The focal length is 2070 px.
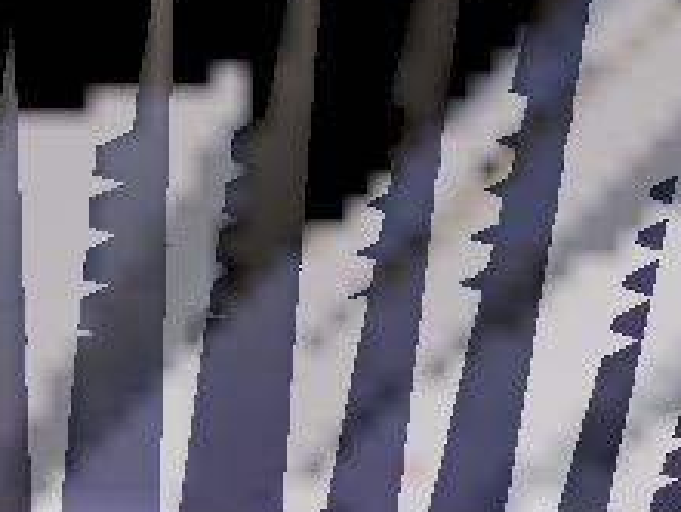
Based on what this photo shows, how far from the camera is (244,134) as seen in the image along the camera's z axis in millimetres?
1683

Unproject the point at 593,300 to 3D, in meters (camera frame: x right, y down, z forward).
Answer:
(0.238, 0.042, 1.959)

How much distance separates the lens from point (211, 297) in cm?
177.2

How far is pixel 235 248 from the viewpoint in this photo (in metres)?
1.751

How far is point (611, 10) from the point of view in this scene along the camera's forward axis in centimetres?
175.7

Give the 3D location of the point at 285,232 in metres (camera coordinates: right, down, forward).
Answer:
(-0.047, -0.020, 1.762)

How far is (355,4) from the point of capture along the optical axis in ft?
5.415

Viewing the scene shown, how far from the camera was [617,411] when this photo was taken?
206.9cm

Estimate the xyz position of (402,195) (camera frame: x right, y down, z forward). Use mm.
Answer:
(53, -52, 1788)

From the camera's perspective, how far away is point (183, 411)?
1.839 m

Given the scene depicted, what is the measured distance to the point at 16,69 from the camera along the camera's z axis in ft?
5.128

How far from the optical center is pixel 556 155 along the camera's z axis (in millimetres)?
1831
